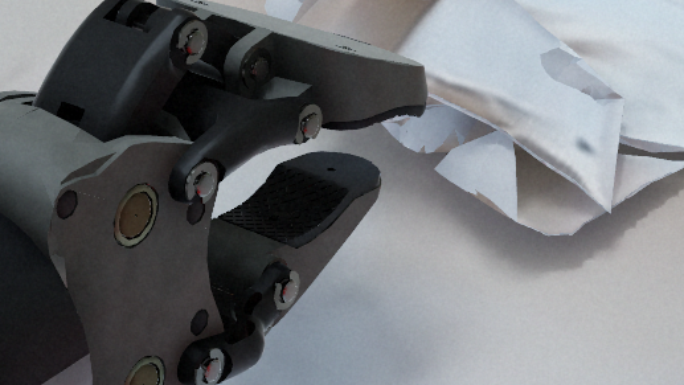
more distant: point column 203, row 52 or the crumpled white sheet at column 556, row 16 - the crumpled white sheet at column 556, row 16
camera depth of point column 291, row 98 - 50 cm
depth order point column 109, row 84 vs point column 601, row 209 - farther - point column 601, row 209
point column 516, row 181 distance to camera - 58 cm
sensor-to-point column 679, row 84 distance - 59 cm
